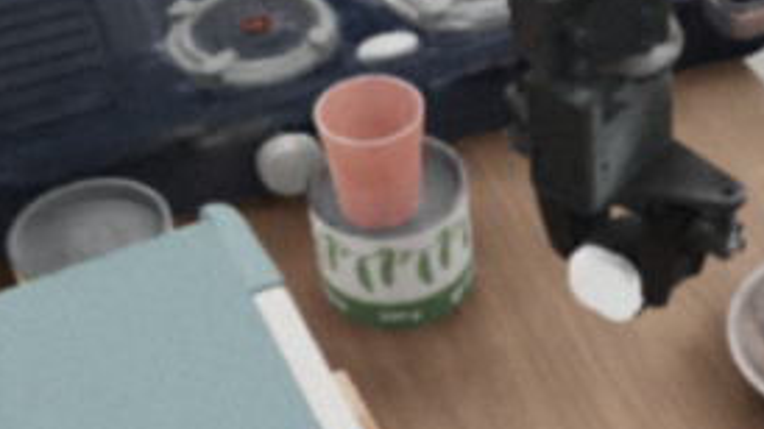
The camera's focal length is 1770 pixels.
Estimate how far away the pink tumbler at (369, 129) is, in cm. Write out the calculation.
True size ~ 6.1 cm
Endpoints: (369, 75), (369, 228)
Apparent size = 228 - 75 = 153 px
Depth = focal length * true size / apparent size = 1770 * 6.1 / 153 = 70.6 cm
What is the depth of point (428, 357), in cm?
72.1
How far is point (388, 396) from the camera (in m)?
0.71
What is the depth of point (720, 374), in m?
0.71
